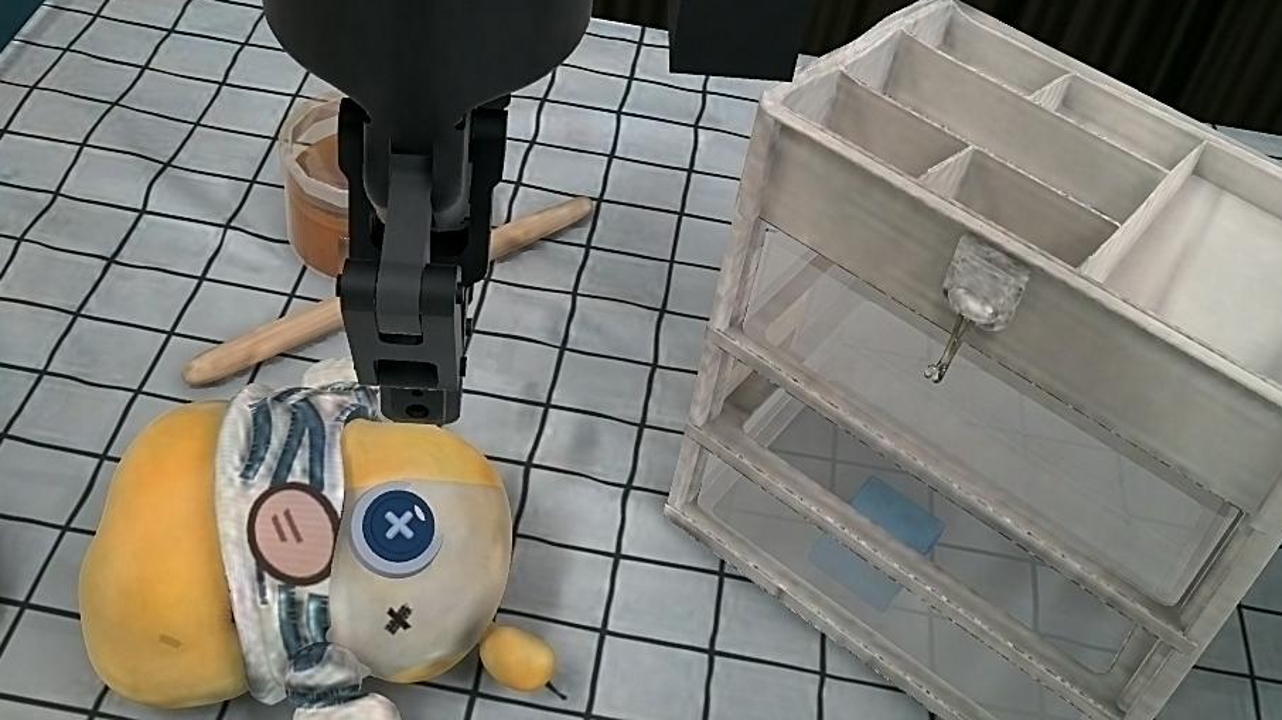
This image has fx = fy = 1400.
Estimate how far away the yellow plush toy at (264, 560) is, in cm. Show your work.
Real size ≈ 16.1 cm
Edge pixels: (79, 601), (509, 507)
Size in pixels = √((509 − 79)² + (601 − 507)²) = 440 px
Distance from the camera = focal length × real size / size in pixels = 1400 × 16.1 / 440 = 51.2 cm
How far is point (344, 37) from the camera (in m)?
0.288
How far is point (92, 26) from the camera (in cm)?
86.2
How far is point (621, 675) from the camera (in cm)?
58.9
